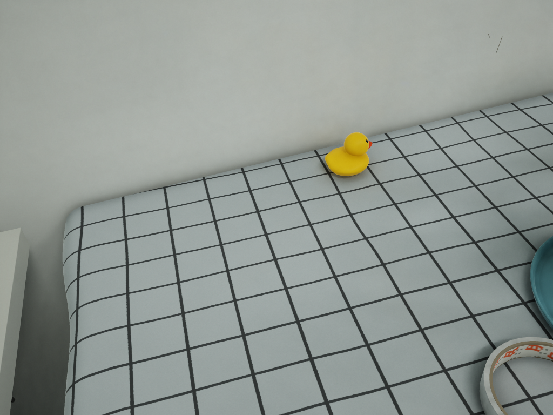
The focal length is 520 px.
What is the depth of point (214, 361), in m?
0.420
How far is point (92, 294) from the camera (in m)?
0.486
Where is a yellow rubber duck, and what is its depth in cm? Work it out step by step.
Pixel: (359, 144)
Edge pixels: (333, 172), (369, 141)
Size in pixels = √((369 - 333)² + (172 - 141)²) = 48 px
Physical size ≈ 5.4 cm
Depth = focal length × physical size / size in pixels = 520 × 5.4 / 48 = 58.5 cm
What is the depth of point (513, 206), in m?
0.536
